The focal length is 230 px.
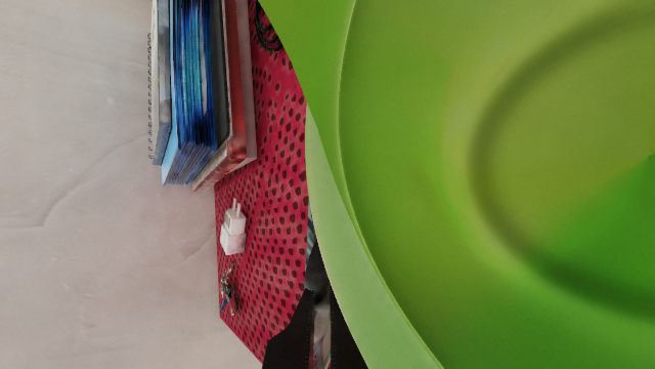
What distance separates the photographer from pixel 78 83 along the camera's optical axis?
0.39 meters

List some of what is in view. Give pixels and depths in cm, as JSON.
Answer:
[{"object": "blue folder", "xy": [175, 106], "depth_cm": 22.6}, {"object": "white charger plug", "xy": [237, 239], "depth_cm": 29.4}, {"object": "grey spiral notebook", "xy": [163, 134], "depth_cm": 25.6}]

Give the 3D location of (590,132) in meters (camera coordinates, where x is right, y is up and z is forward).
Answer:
(0.078, 0.015, 0.069)

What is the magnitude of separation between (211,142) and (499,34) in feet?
0.79

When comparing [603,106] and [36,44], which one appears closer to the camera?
[603,106]

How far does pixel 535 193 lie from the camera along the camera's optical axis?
79 millimetres

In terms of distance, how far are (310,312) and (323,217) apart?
6.7 centimetres

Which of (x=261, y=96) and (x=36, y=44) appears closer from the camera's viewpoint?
(x=261, y=96)

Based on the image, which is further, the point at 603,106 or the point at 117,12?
the point at 117,12

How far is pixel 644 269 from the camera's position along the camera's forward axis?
62mm

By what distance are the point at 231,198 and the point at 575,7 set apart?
1.198 feet

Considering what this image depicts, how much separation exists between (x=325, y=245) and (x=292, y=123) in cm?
19.3

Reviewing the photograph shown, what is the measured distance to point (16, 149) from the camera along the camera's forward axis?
0.34m

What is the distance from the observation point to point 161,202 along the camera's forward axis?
1.415ft

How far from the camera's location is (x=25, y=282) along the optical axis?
0.32 metres

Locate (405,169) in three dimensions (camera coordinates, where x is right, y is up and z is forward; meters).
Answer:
(0.021, 0.004, 0.063)

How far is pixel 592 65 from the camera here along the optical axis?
6.9 cm

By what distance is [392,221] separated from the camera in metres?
0.05
